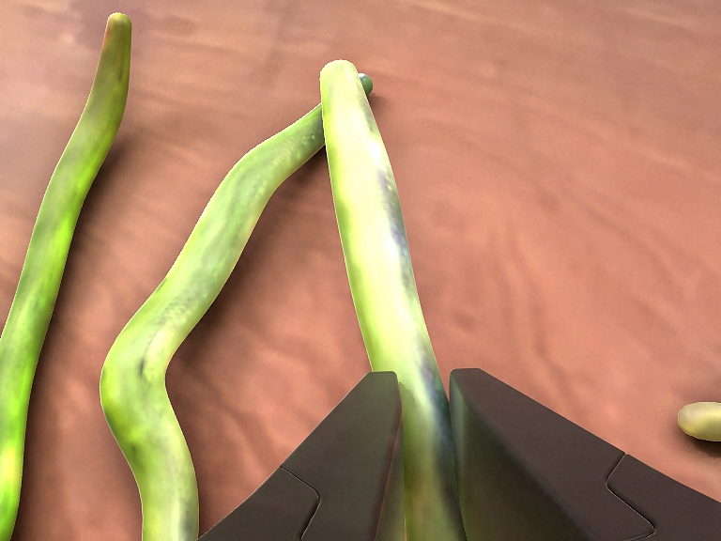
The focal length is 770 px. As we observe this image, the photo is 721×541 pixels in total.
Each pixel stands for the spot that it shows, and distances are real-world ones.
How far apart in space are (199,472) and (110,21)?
99mm

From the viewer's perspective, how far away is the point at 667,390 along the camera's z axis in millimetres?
141

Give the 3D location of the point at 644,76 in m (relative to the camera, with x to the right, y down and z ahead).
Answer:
(0.064, -0.044, 0.174)

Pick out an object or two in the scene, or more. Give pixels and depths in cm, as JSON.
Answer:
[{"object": "bean pod", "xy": [166, 498], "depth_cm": 13.2}]

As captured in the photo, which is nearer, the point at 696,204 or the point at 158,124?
the point at 696,204

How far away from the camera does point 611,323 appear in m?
0.15

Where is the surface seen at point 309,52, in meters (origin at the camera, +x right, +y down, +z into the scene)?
(-0.012, -0.053, 0.189)

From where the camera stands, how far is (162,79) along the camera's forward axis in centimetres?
19.0

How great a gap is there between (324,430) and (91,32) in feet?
0.51

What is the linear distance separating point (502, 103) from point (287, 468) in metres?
0.12

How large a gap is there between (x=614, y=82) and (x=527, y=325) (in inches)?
2.51

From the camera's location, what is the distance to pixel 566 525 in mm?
63

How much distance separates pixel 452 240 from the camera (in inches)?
6.30

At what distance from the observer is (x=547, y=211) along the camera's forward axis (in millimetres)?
161

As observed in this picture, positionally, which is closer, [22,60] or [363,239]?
[363,239]

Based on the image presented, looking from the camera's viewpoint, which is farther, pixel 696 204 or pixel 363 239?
pixel 696 204

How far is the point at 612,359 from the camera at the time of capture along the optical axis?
0.14 m

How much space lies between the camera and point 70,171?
0.17 m
